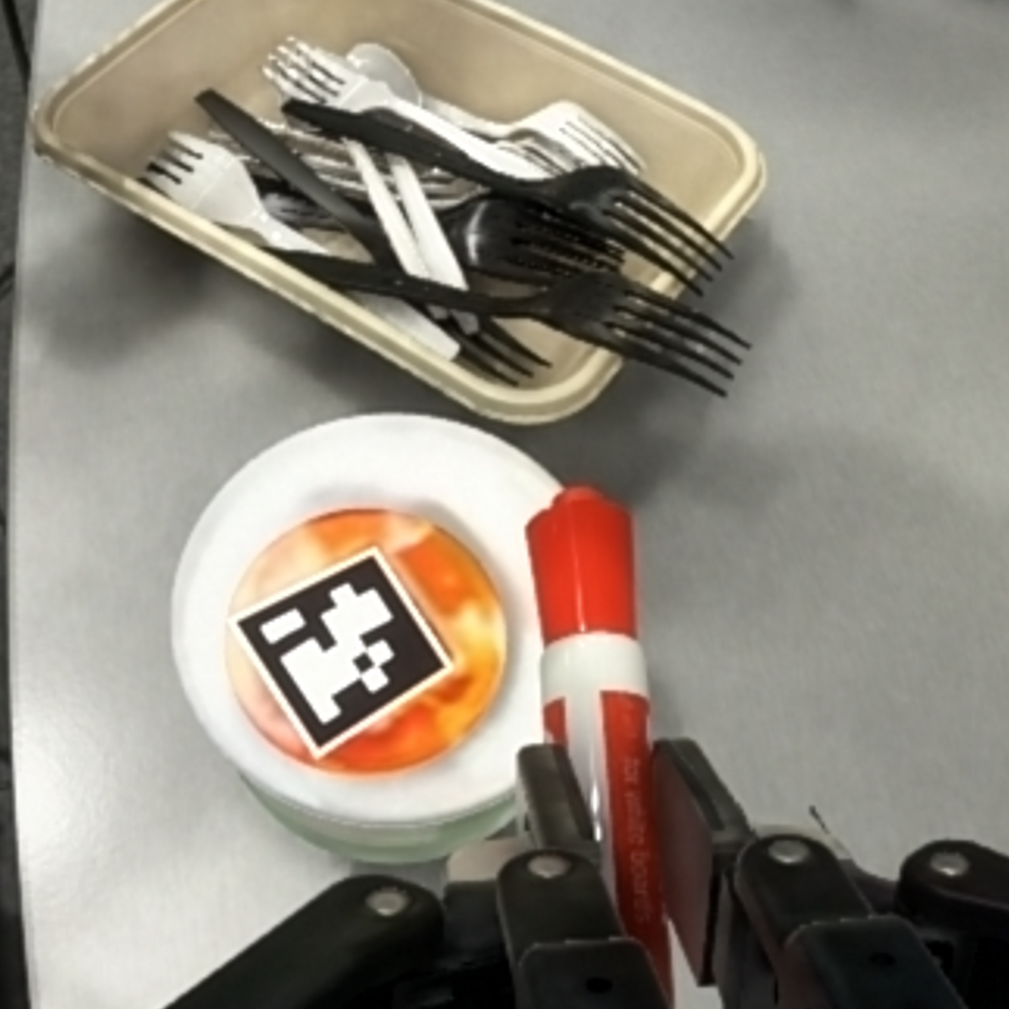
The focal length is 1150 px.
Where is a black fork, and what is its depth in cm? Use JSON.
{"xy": [573, 304], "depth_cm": 31.7}
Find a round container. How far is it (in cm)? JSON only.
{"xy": [379, 651], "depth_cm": 25.2}
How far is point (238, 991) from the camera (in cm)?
10.5
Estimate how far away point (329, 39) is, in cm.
41.0
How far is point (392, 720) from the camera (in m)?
0.247
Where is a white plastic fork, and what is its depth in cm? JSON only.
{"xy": [551, 126], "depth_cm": 36.4}
